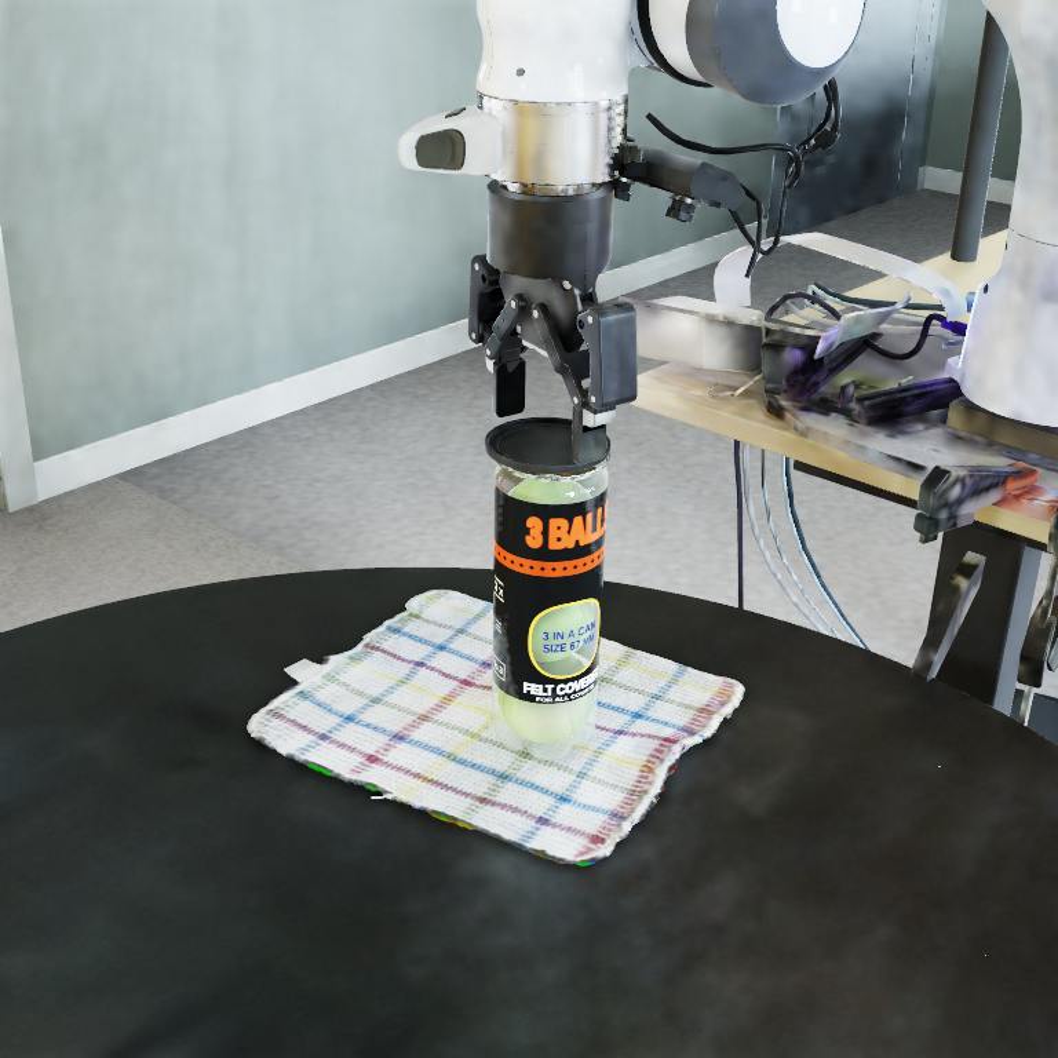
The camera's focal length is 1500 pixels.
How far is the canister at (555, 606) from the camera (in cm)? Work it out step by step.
True size ≈ 7.2 cm
Edge pixels: (493, 605), (601, 607)
Apparent size = √((601 − 493)² + (607 − 605)²) = 108 px
Distance = focal length × true size ÷ apparent size = 1500 × 7.2 ÷ 108 = 100.0 cm
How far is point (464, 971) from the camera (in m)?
0.858
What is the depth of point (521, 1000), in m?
0.839
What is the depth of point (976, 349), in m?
1.242
